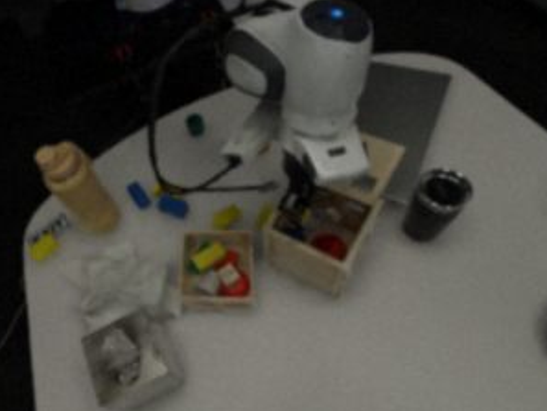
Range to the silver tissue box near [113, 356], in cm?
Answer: ~60.7 centimeters
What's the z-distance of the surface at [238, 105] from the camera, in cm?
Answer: ~101.9 centimeters
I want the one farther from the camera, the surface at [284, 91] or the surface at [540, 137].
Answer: The surface at [540, 137]
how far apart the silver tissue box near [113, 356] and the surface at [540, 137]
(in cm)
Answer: ~89.0 centimeters
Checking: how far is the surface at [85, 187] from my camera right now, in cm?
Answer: ~70.4 centimeters
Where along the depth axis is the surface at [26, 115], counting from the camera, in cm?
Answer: ~193.1 centimeters
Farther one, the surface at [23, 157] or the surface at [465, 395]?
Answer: The surface at [23, 157]
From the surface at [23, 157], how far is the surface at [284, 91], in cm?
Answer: ~180.2 centimeters
